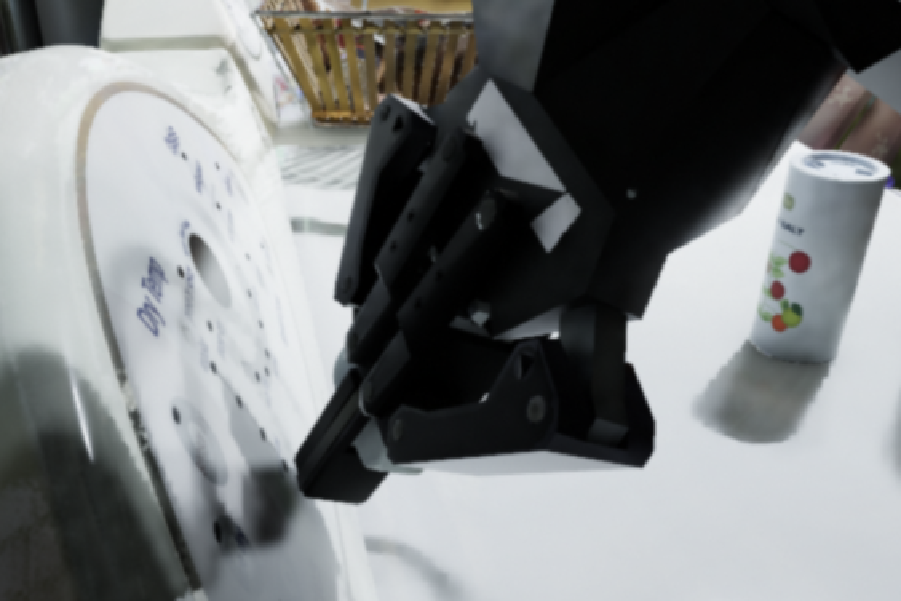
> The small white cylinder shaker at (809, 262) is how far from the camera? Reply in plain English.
Maybe 40.0 cm.
